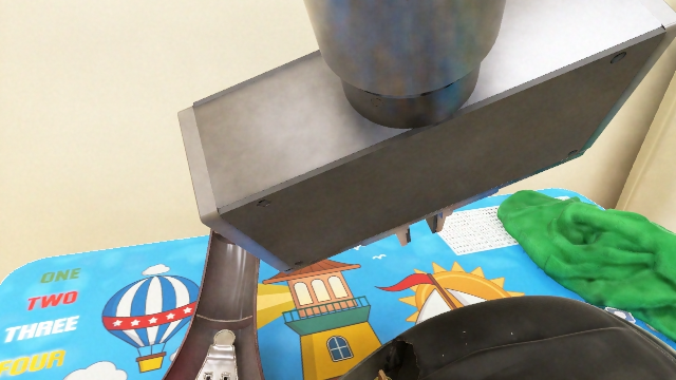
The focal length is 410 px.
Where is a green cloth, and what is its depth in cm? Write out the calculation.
Location: (567, 240)
Edges: (577, 295), (616, 210)
Apparent size = sqrt((616 - 577)^2 + (295 - 210)^2) = 94 px
True size: about 8.4 cm
Depth = focal length * true size / apparent size = 410 * 8.4 / 94 = 36.6 cm
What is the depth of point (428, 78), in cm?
9.5
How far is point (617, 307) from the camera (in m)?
0.340
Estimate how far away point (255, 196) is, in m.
0.122
